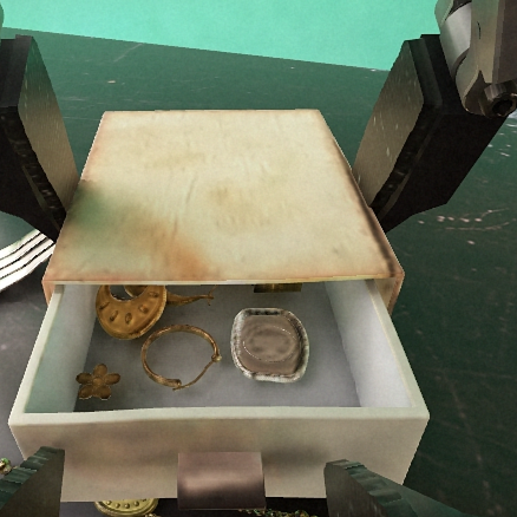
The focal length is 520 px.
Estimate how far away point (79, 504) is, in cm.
12.0
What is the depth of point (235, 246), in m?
0.110
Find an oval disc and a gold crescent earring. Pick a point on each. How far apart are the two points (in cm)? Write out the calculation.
Oval disc: at (260, 344), depth ≈ 12.1 cm
Gold crescent earring: at (124, 322), depth ≈ 12.3 cm
Offset in the image plane ≈ 3.2 cm
Depth offset = 12.3 − 12.1 = 0.2 cm
Distance = √(offset in the image plane² + depth offset²) = √(3.2² + 0.2²) = 3.2 cm
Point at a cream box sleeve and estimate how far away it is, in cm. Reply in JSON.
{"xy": [250, 163], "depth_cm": 13.8}
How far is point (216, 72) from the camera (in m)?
0.353
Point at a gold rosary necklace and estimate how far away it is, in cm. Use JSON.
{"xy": [111, 510], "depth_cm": 11.6}
